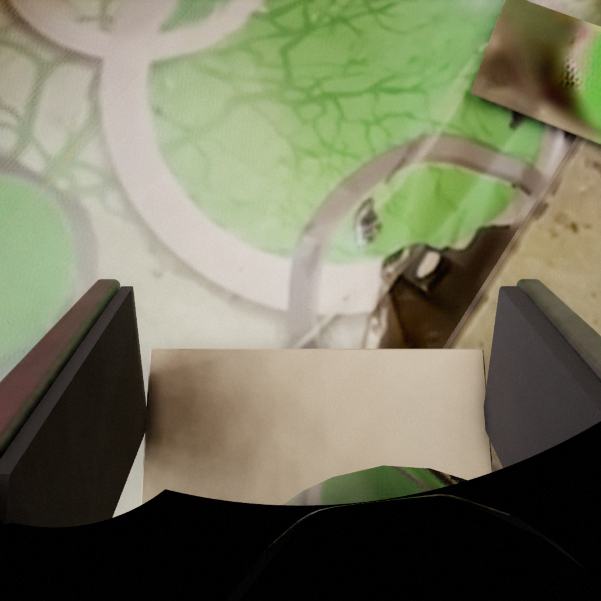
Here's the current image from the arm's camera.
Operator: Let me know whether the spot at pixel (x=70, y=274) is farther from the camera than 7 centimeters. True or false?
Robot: true
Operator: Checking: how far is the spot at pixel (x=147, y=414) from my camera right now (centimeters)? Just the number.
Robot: 11.8
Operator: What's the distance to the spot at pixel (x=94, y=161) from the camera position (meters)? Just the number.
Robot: 0.178
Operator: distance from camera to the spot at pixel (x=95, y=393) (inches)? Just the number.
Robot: 3.5
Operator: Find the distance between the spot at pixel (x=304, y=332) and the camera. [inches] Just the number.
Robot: 6.5
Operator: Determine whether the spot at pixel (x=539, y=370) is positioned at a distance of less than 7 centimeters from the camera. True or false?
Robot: false
